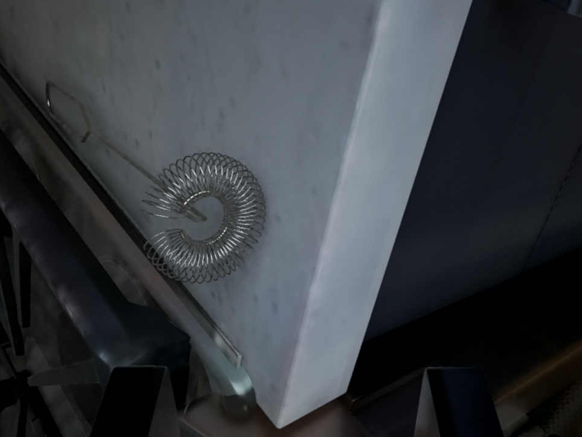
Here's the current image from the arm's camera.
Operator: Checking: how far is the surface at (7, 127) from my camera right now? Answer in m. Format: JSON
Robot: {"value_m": 0.598}
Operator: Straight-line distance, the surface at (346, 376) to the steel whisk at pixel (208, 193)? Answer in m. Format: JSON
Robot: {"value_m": 0.106}
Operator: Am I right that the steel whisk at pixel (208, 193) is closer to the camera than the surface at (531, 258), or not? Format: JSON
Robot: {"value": true}
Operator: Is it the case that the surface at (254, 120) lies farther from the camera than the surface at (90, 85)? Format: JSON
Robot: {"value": false}
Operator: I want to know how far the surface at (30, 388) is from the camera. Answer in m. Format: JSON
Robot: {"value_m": 0.675}
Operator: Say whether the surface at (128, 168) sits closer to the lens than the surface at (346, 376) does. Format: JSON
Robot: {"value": false}
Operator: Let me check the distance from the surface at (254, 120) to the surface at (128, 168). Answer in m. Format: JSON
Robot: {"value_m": 0.120}
